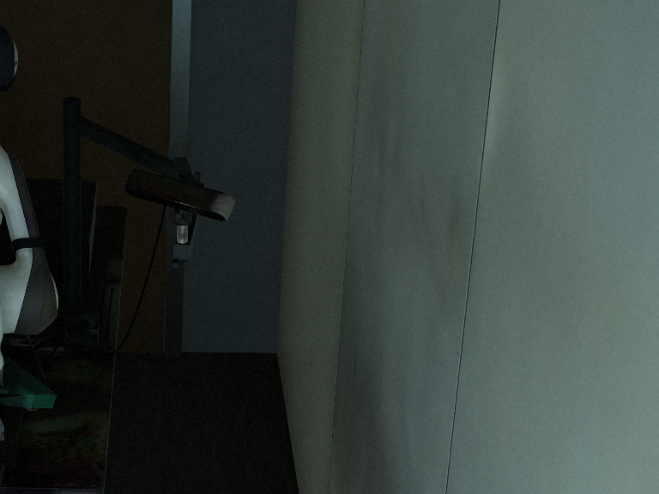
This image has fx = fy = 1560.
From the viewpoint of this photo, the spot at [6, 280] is 2.16 m away.
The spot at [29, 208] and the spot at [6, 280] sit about 0.11 m from each other.
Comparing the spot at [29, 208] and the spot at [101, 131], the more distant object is the spot at [101, 131].
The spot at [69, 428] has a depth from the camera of 2.70 m.
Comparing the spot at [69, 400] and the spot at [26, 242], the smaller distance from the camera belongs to the spot at [26, 242].
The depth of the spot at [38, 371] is 2.88 m.
